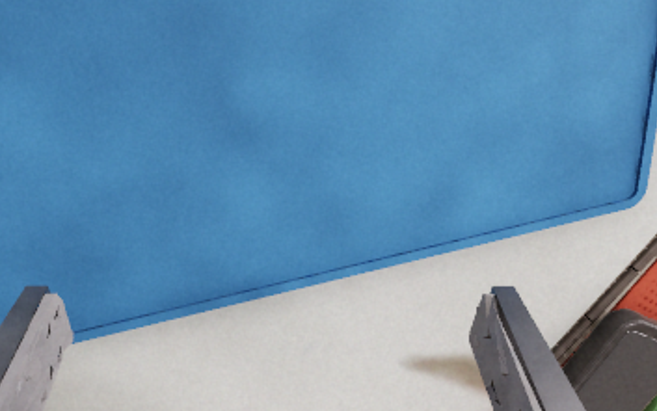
* **the spot at x=261, y=125 observed depth:** 165 mm
* **the spot at x=129, y=224 depth:** 167 mm
* **the spot at x=272, y=179 distance to camera:** 174 mm
* **the spot at x=159, y=80 vs the spot at x=628, y=101 farther:** the spot at x=628, y=101
* **distance between the spot at x=129, y=224 and the spot at x=272, y=179:** 49 mm
* **the spot at x=205, y=291 depth from viewpoint:** 184 mm
* **distance camera to the spot at x=15, y=170:** 151 mm
